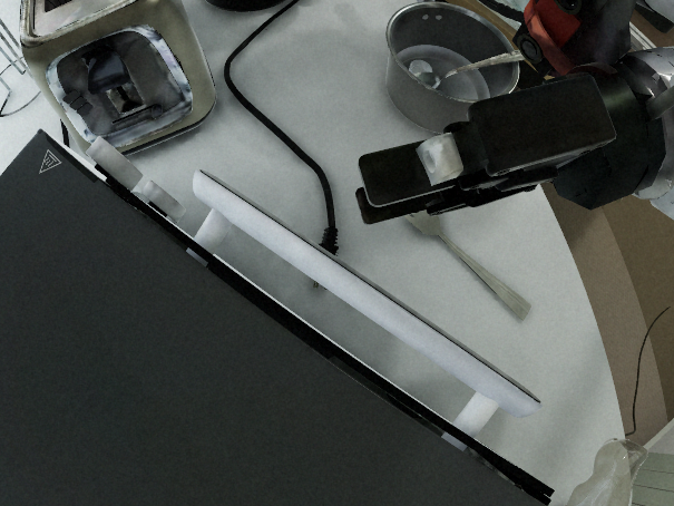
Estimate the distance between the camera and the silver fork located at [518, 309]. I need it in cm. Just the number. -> 39.2
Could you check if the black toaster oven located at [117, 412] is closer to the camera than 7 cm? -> No
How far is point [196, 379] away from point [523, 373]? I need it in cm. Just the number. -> 34.0
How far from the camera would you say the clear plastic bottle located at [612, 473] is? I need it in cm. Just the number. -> 30.0
